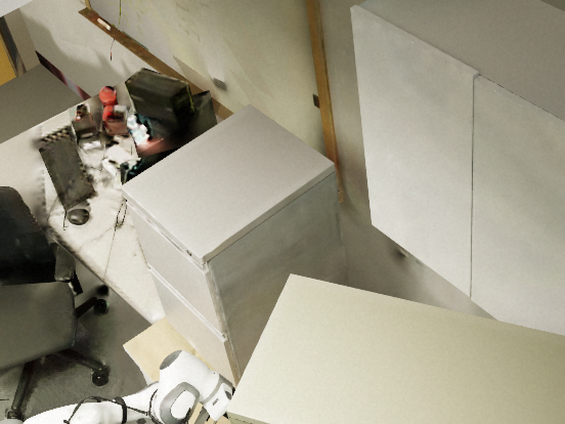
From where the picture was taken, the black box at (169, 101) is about 11.4ft away.
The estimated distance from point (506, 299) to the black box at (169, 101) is 5.4ft.
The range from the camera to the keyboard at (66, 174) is 12.8ft.
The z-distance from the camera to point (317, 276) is 9.2ft.
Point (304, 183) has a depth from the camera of 8.2ft.
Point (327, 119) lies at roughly 10.3ft from the camera.
